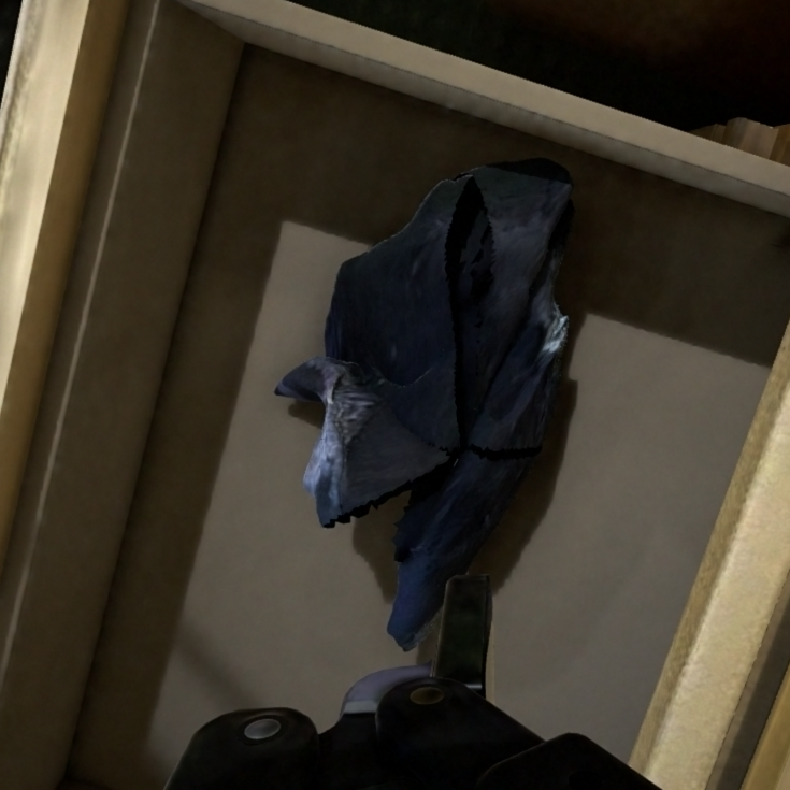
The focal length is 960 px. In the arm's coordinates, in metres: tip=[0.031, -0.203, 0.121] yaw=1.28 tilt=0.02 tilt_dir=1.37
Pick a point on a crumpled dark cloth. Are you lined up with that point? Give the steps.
Crumpled dark cloth: at (454, 290)
Going straight down, the gripper lands at: (591, 370)
Offset right in the image ≈ -0.051 m
Offset up in the image ≈ 0.040 m
Image right, in the arm's axes = (cos(yaw), sin(yaw)) = (cos(1.28), sin(1.28)) = (0.287, 0.958)
Image up, in the arm's axes = (-sin(yaw), cos(yaw)) = (-0.958, 0.287)
Move = offset right × image right + offset up × image up = -0.051 × (0.287, 0.958) + 0.040 × (-0.958, 0.287) = (-0.053, -0.037) m
New position = tip + move = (0.031, -0.203) + (-0.053, -0.037) = (-0.022, -0.240) m
Distance to move = √((-0.053)² + (-0.037)²) = 0.065 m
Lined up (within 0.02 m)? 0.065 ≥ 0.02, so no
